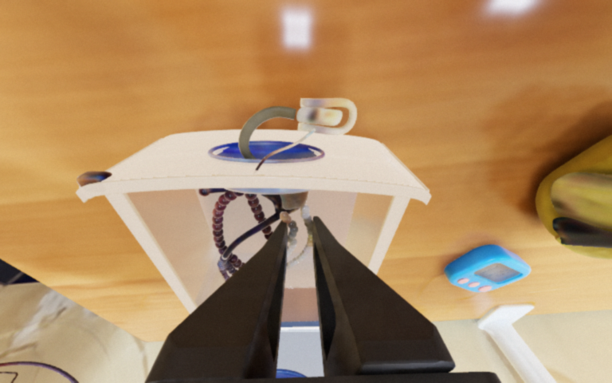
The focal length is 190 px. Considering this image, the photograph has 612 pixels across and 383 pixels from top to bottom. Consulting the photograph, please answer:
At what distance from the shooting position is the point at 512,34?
0.299 feet

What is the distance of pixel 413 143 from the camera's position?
0.122 m

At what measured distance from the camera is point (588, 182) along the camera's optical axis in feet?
0.372

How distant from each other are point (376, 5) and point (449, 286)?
29.4cm

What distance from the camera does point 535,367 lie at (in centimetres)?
25.0

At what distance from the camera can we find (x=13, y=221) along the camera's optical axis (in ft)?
0.493

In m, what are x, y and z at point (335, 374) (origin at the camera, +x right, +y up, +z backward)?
(0.009, -0.057, -0.059)

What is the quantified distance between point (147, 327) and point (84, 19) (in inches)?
14.39

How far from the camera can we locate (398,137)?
0.393 ft

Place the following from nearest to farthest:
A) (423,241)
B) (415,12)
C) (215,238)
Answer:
1. (415,12)
2. (215,238)
3. (423,241)

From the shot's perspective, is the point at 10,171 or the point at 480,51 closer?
the point at 480,51

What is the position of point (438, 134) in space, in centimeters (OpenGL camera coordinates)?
(8.4, 3.6, -11.9)

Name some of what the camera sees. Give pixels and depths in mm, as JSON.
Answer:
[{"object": "white gooseneck stand", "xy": [526, 365], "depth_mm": 255}, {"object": "blue digital timer", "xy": [500, 266], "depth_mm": 185}, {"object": "dark cable", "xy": [63, 373], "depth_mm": 288}]

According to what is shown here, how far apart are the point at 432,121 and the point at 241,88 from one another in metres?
0.113

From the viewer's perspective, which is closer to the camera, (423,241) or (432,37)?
(432,37)

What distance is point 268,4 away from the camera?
0.082 m

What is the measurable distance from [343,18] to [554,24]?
101 mm

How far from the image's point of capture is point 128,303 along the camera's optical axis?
23.5cm
